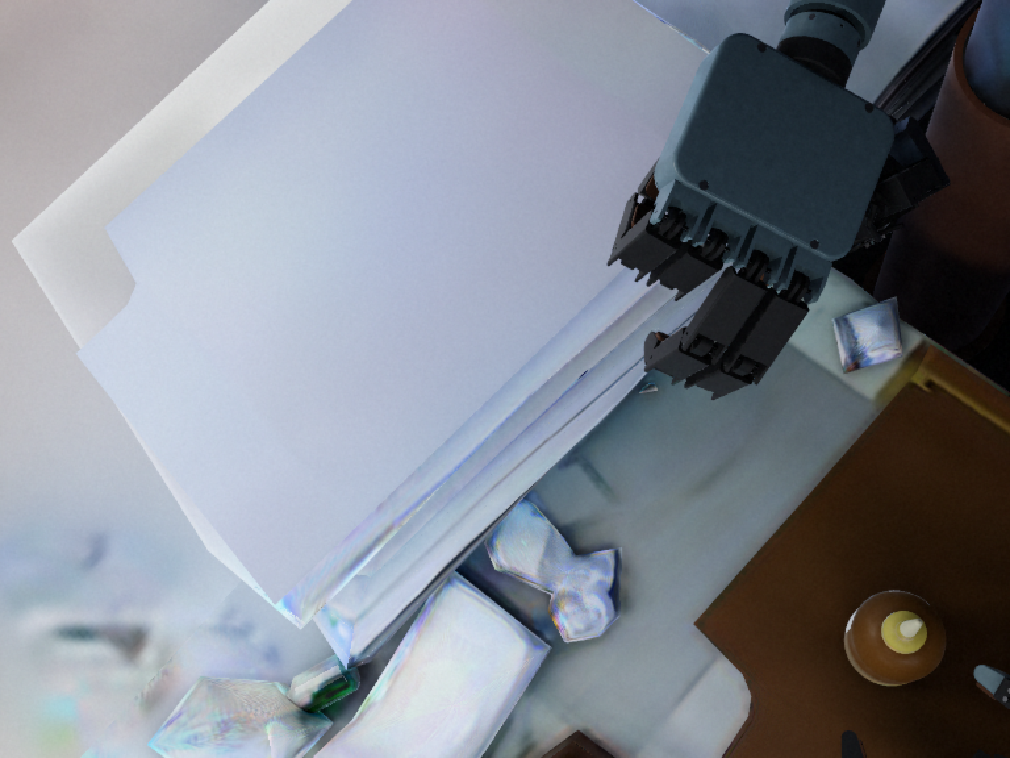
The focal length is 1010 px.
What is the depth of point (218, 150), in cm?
92.5
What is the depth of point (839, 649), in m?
0.865
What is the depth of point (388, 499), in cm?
78.7
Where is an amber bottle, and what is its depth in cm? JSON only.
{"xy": [865, 661], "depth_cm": 77.4}
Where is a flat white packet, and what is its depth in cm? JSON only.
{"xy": [466, 677], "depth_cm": 89.3}
